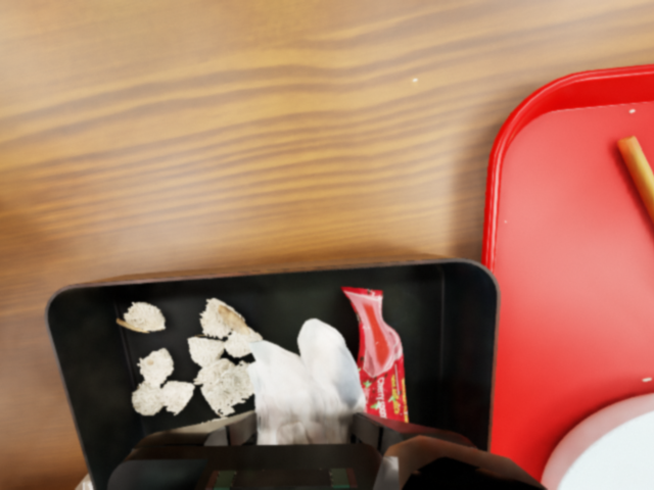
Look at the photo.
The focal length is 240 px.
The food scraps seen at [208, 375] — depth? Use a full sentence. The food scraps seen at [208, 375] have a depth from the camera of 170mm.
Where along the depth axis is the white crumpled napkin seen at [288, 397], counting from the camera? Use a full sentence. Measured from the camera, the white crumpled napkin seen at [288, 397] is 121mm away.
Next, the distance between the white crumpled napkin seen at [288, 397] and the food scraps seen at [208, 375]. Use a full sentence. The actual distance between the white crumpled napkin seen at [288, 397] and the food scraps seen at [208, 375] is close to 85mm.
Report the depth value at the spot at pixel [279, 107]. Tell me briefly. The spot at pixel [279, 107] is at a depth of 160mm.
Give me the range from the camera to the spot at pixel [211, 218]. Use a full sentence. Looking through the camera, the spot at pixel [211, 218] is about 170mm away.
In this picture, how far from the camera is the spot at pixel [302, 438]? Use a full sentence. In camera coordinates, the spot at pixel [302, 438] has a depth of 118mm.
